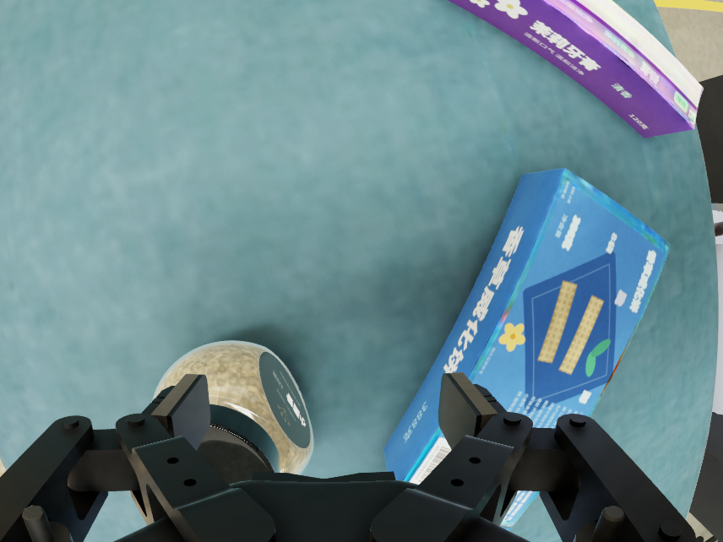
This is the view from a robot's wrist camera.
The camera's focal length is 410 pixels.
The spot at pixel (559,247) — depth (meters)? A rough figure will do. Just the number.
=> 0.21
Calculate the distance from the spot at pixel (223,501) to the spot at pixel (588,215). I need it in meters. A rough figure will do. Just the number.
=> 0.22
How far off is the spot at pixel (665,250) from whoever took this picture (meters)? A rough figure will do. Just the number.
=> 0.21
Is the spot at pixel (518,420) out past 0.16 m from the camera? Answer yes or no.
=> No
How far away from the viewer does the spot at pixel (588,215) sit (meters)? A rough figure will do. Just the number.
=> 0.21
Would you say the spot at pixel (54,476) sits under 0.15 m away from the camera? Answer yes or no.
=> Yes
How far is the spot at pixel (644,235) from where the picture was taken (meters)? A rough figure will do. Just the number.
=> 0.21
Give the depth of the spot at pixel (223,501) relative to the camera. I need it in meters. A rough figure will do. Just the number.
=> 0.06
